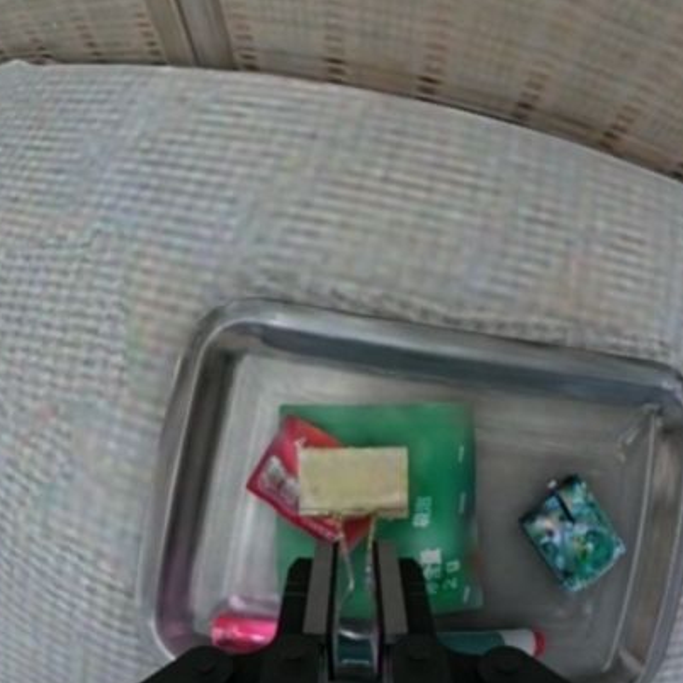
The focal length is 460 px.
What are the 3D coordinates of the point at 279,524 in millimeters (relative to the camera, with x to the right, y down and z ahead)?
(-28, 82, 196)

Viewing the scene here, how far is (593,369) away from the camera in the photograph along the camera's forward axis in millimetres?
190

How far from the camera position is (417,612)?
101 millimetres

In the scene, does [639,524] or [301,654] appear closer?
[301,654]

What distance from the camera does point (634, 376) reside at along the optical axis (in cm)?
18.9

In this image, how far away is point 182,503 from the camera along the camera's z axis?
0.190 metres

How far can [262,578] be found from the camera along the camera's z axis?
0.639ft

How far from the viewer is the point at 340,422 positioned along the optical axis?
204 millimetres

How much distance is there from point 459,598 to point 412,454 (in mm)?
73

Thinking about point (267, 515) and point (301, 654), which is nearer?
point (301, 654)

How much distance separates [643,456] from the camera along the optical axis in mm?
199

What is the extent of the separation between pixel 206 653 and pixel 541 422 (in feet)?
0.577

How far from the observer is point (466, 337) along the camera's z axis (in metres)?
0.196

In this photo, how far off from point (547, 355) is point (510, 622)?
13.0cm

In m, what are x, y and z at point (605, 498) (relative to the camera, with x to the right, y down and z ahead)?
(0.128, 0.081, 0.195)

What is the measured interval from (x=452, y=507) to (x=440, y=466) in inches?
0.77

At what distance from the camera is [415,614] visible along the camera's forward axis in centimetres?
10.1

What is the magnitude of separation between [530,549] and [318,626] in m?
0.140

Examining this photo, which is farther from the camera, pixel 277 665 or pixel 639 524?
pixel 639 524

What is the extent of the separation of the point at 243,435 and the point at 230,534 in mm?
47

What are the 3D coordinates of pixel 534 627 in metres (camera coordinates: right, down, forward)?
(0.091, 0.142, 0.184)
